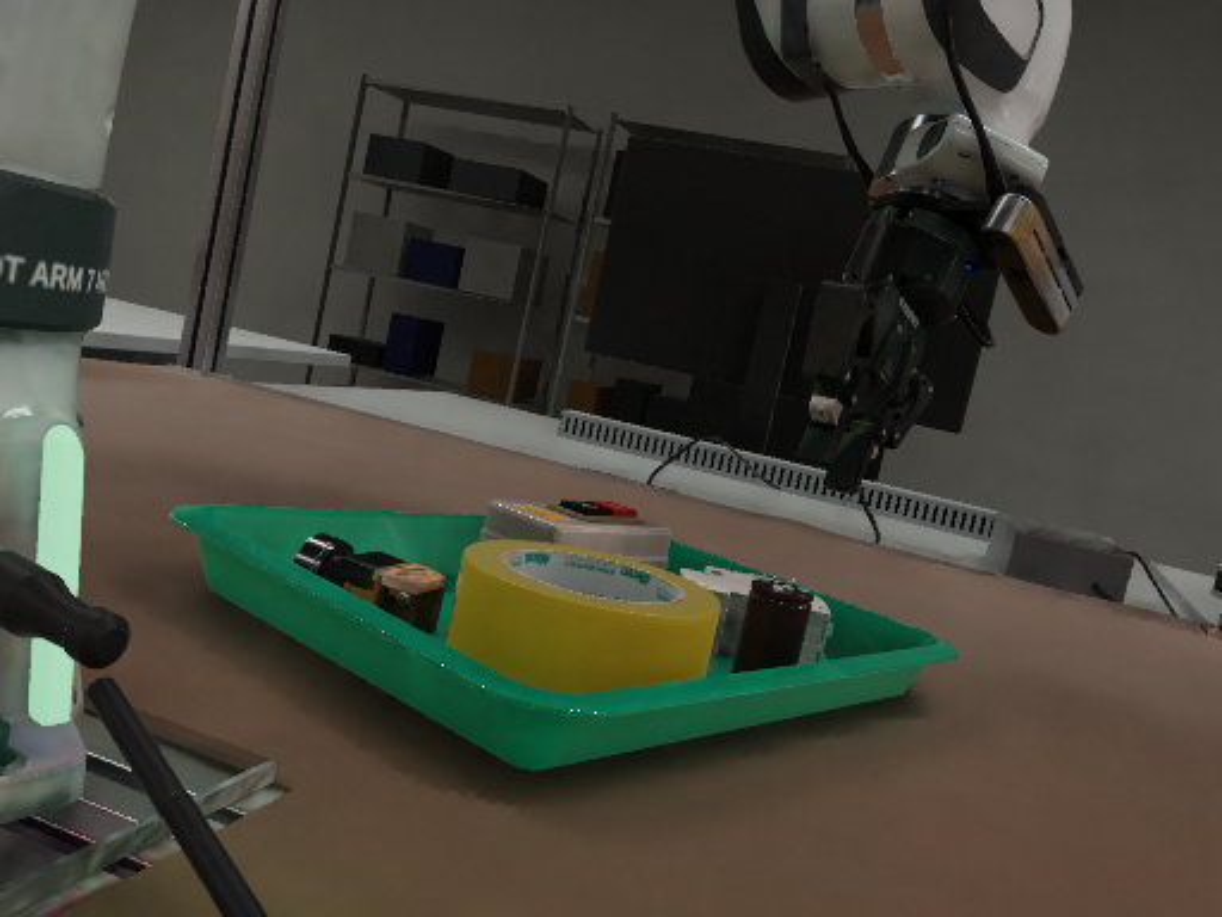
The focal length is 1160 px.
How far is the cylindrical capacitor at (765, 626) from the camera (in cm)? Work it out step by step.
Real span ≈ 2.9 cm
Opposite edges: (742, 621), (804, 635)
Span in pixels = sqrt((804 - 742)^2 + (635 - 621)^2) = 64 px
Depth = focal length * real span / span in pixels = 1160 * 2.9 / 64 = 52.6 cm
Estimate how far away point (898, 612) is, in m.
0.85
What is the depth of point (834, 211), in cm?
174.5
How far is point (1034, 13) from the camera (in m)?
0.70
